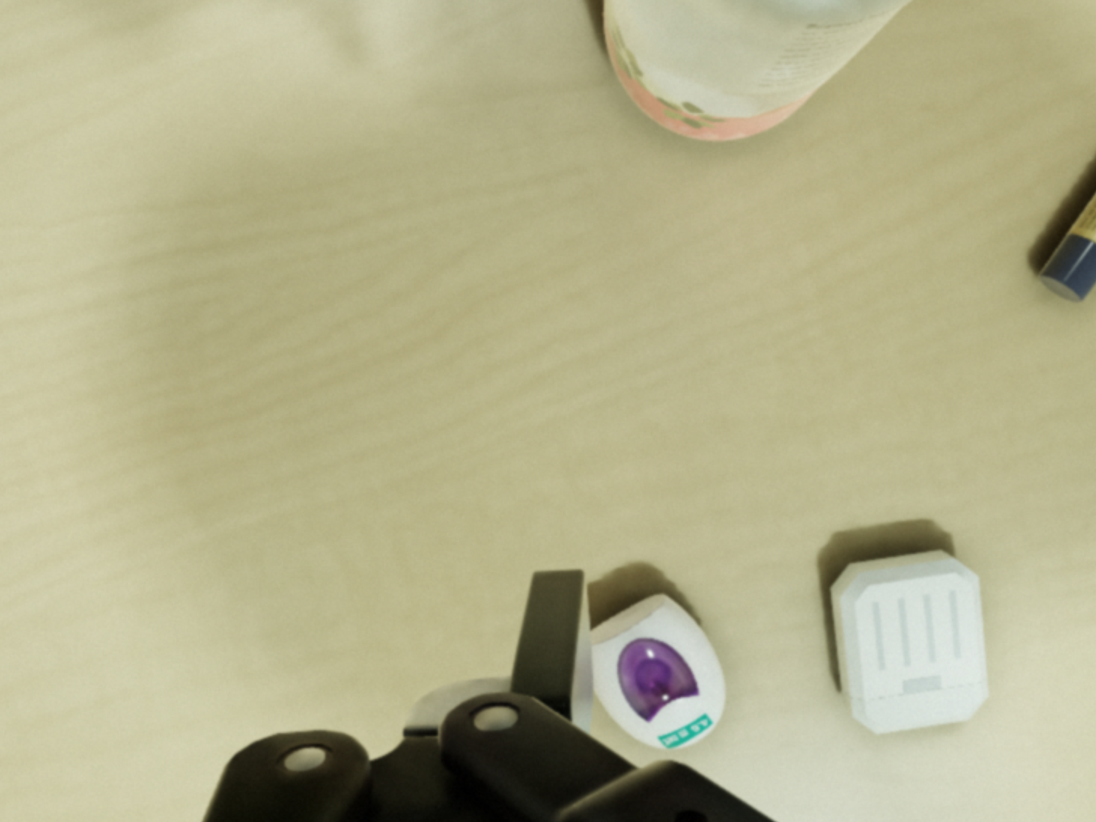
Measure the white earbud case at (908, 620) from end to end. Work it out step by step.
Actual span ≈ 5.4 cm
Endpoints: (901, 555), (920, 727)
Span in pixels = √((920 − 901)² + (727 − 555)²) = 173 px
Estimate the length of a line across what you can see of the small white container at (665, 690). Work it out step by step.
Actual span ≈ 4.7 cm
Endpoints: (621, 613), (695, 742)
Span in pixels = √((695 − 621)² + (742 − 613)²) = 149 px
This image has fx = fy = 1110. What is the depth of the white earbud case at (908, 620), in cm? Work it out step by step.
Depth = focal length × actual span ÷ span in pixels = 1110 × 5.4 ÷ 173 = 34.6 cm
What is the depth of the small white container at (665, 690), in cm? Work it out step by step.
Depth = focal length × actual span ÷ span in pixels = 1110 × 4.7 ÷ 149 = 35.0 cm
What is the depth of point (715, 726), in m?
0.371
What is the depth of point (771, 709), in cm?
37.1
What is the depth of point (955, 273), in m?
0.347
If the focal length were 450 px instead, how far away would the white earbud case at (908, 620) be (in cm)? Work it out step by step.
Depth = focal length × actual span ÷ span in pixels = 450 × 5.4 ÷ 173 = 14.0 cm
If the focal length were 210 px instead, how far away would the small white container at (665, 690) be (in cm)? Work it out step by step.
Depth = focal length × actual span ÷ span in pixels = 210 × 4.7 ÷ 149 = 6.6 cm
